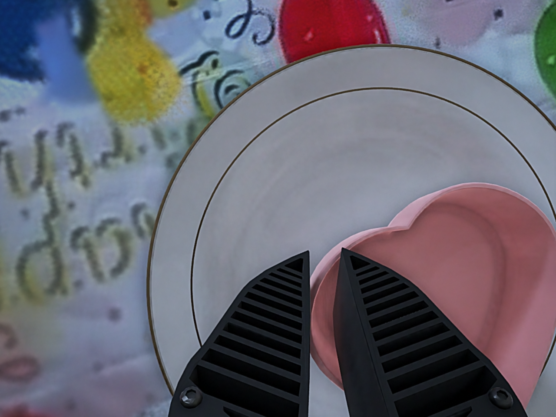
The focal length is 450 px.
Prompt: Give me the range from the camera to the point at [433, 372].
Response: ~86 millimetres.

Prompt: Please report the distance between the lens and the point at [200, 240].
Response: ~143 millimetres.

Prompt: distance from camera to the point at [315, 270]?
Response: ~125 millimetres.

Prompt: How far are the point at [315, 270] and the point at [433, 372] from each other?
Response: ~46 millimetres.

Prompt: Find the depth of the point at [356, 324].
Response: ~95 millimetres.

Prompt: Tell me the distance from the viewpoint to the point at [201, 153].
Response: ~140 millimetres.

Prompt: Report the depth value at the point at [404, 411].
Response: ~80 millimetres.

